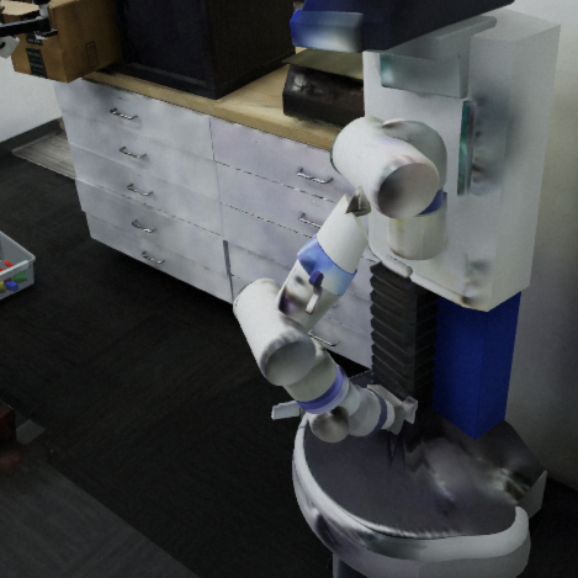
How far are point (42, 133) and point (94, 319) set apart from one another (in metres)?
1.675

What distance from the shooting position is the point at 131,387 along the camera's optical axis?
247.6 cm

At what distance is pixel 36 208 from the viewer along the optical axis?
345.2 cm

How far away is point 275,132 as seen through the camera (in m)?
2.058

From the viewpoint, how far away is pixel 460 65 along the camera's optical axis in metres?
1.198

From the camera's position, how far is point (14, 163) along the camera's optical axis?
3.844 m

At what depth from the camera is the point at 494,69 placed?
1.186 metres

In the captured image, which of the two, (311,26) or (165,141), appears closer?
(311,26)

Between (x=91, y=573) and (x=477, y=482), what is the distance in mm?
990

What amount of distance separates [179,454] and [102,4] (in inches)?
53.28

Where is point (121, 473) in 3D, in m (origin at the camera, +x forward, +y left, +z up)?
(2.195, 0.472, -0.519)

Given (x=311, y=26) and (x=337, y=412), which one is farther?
(x=337, y=412)

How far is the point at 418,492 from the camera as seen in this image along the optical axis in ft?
5.279

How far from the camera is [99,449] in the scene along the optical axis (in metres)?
2.274

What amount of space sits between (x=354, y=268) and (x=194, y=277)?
149.8cm

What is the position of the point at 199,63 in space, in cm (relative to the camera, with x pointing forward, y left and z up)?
(217.7, 26.2, 65.6)

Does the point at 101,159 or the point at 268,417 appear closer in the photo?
the point at 268,417
